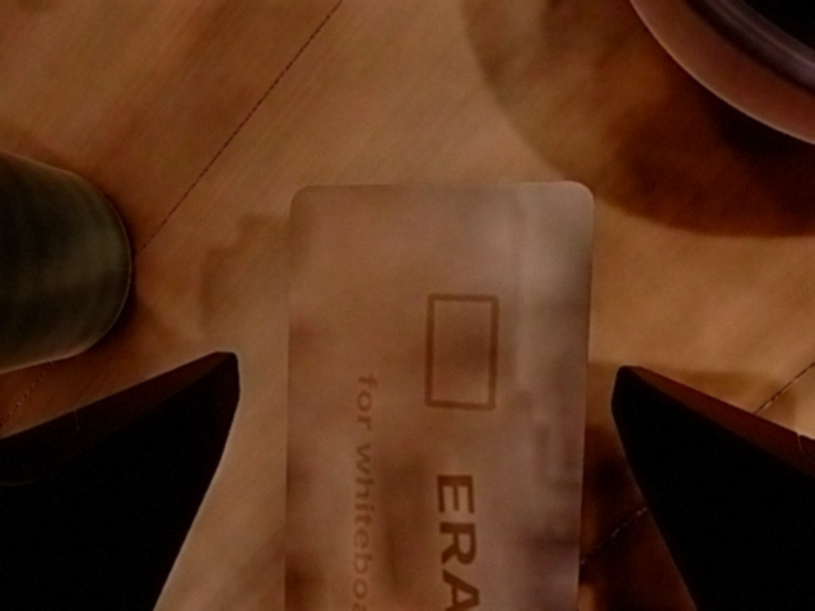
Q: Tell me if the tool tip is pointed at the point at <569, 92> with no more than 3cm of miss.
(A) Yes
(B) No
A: B
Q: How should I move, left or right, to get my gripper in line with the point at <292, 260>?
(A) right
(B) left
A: B
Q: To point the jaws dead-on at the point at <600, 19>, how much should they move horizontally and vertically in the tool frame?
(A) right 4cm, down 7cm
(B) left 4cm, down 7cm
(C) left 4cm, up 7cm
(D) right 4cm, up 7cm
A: D
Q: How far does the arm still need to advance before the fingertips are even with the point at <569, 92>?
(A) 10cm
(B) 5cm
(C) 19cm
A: B
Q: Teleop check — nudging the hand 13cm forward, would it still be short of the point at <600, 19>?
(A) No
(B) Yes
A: A
